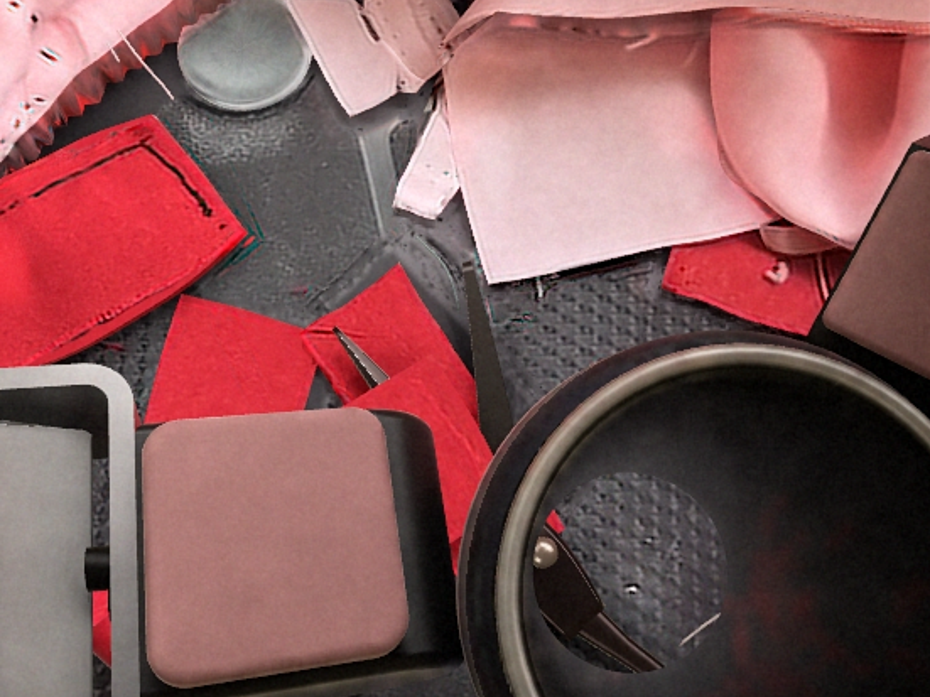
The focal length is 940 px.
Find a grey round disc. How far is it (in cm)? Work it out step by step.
Position in the image: (274, 51)
Edge pixels: (196, 91), (293, 17)
Span in pixels = √((293 - 196)² + (91 - 17)²) = 122 px
Actual span ≈ 3.3 cm
Distance = focal length × actual span / span in pixels = 940 × 3.3 / 122 = 25.4 cm
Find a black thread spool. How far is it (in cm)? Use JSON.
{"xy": [871, 529], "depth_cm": 8.3}
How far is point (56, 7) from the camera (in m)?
0.227
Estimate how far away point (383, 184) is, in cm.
24.6
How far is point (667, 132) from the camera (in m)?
0.249
